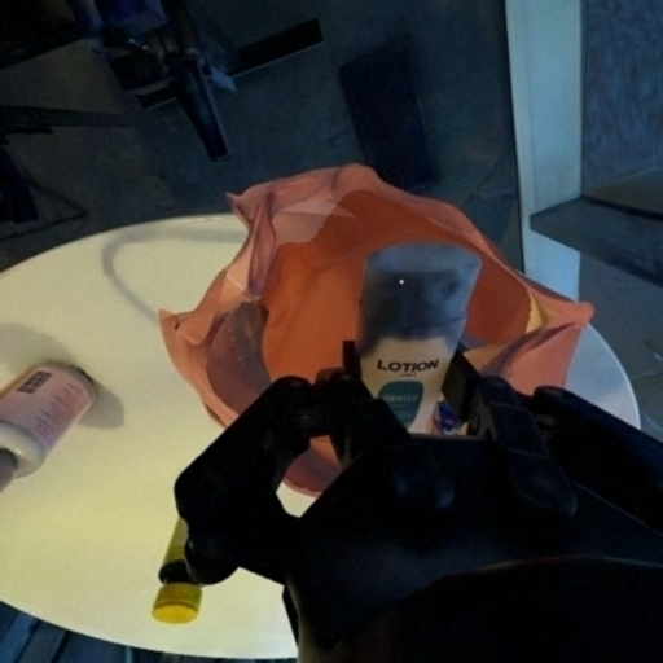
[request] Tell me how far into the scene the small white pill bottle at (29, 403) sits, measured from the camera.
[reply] around 23.5cm
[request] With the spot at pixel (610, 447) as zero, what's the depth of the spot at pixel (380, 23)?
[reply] around 86.7cm
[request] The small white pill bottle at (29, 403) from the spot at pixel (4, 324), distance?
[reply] around 7.0cm
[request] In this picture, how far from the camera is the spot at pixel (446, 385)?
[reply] around 15.4cm
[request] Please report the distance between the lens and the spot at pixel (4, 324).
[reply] around 25.3cm
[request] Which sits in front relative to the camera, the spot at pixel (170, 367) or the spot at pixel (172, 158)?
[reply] the spot at pixel (170, 367)
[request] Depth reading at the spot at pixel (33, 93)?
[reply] around 101.1cm
